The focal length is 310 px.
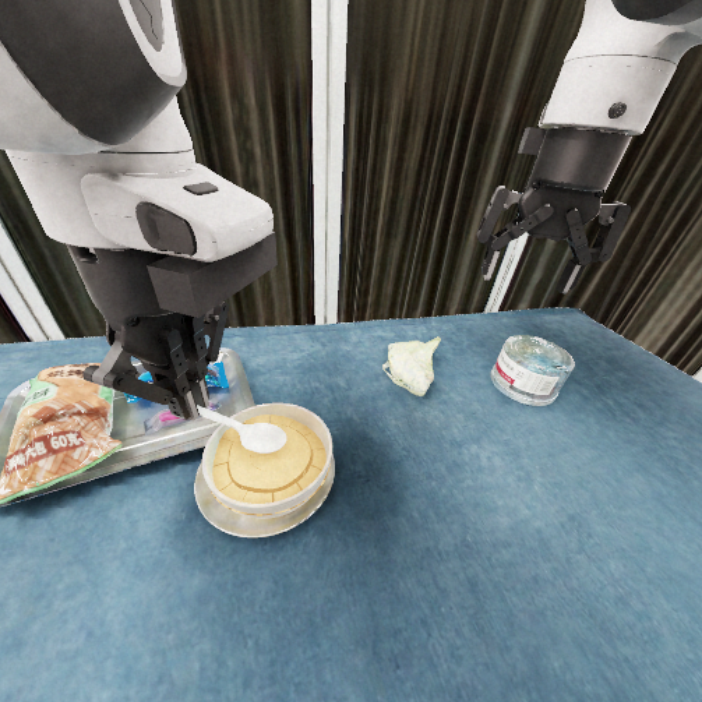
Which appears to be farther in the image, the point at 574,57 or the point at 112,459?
the point at 112,459

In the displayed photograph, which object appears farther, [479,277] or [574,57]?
[479,277]

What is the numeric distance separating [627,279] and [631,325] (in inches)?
4.53

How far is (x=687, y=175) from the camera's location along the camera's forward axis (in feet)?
1.874

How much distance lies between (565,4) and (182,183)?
0.740 m

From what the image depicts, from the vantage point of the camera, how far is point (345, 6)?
1.529 ft

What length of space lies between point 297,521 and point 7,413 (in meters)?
0.346

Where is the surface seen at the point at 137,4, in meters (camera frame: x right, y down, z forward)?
(-0.062, -0.102, 0.098)

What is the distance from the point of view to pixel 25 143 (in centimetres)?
10.1

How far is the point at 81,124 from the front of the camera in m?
0.098

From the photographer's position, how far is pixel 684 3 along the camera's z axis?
170mm

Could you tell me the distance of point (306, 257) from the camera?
65.0 centimetres

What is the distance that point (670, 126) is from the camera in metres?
0.556

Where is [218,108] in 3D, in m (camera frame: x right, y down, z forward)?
(-0.193, -0.357, 0.482)

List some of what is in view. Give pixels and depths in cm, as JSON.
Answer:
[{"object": "white spoon", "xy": [249, 434], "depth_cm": 31.0}, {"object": "bowl", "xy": [300, 412], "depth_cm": 34.1}, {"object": "clear plastic jar", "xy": [547, 374], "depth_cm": 42.0}, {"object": "crumpled paper", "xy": [406, 367], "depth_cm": 46.1}]

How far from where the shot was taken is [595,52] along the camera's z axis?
261mm

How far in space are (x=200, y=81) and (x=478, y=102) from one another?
0.464 metres

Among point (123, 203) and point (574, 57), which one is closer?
point (123, 203)
